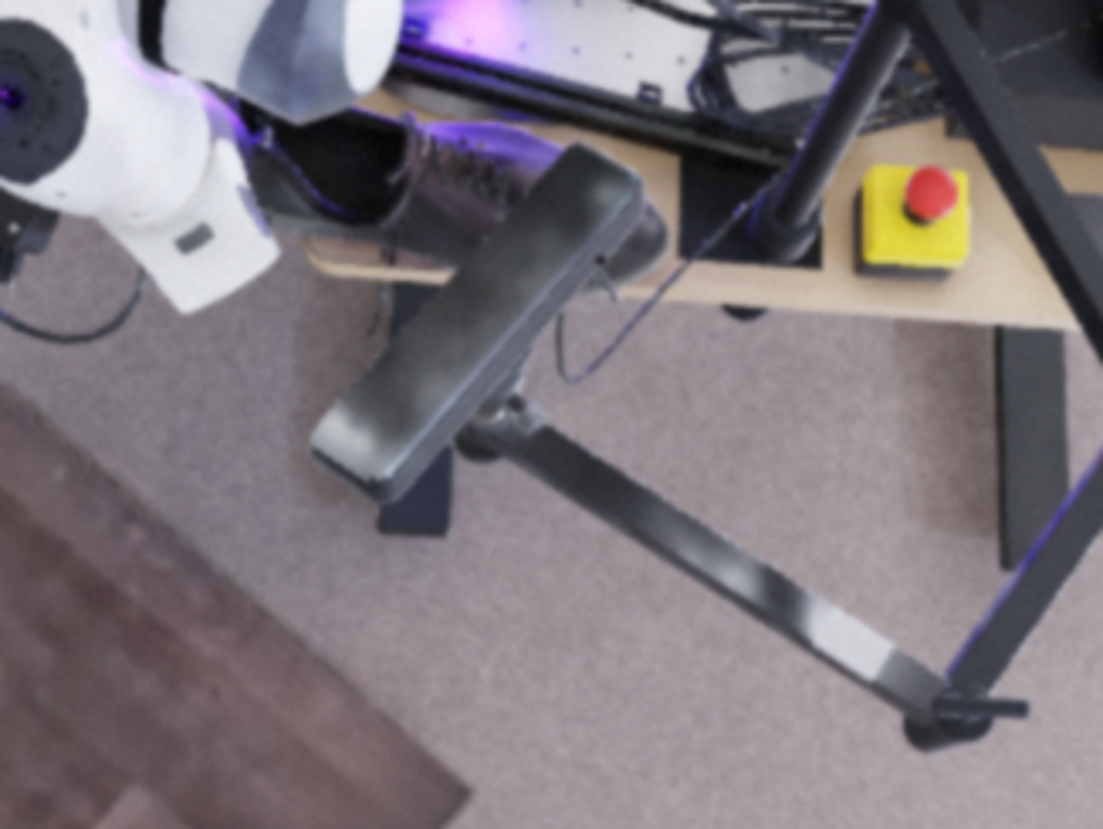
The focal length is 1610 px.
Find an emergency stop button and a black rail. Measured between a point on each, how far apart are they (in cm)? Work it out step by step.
Emergency stop button: at (898, 241), depth ~ 115.5 cm
Black rail: at (526, 89), depth ~ 117.9 cm
Gap in the image plane ~ 29.3 cm
Depth gap = 117.9 - 115.5 = 2.4 cm
Distance = sqrt(gap in the image plane**2 + depth gap**2) = sqrt(29.3**2 + 2.4**2) = 29.4 cm
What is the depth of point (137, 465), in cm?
188.4
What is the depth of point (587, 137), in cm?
121.0
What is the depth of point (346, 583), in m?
1.882
